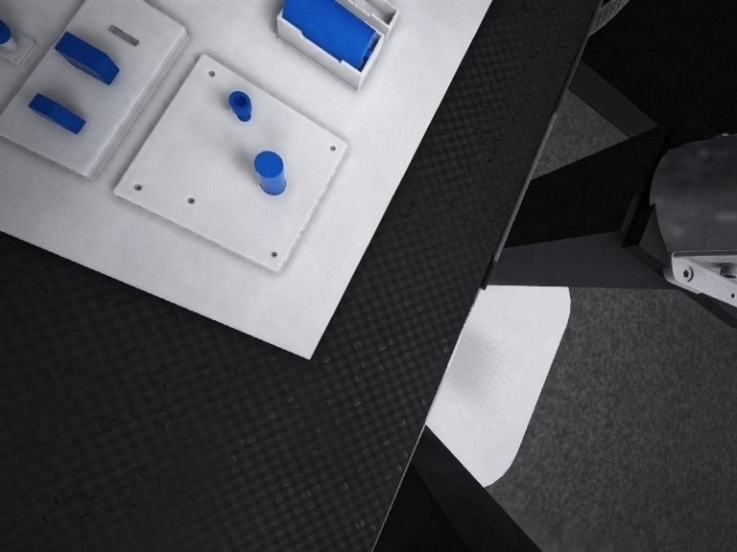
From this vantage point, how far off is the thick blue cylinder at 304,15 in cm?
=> around 23.4 centimeters
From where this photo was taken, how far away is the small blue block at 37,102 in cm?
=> around 20.8 centimeters
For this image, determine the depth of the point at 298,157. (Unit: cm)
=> around 25.2 centimeters
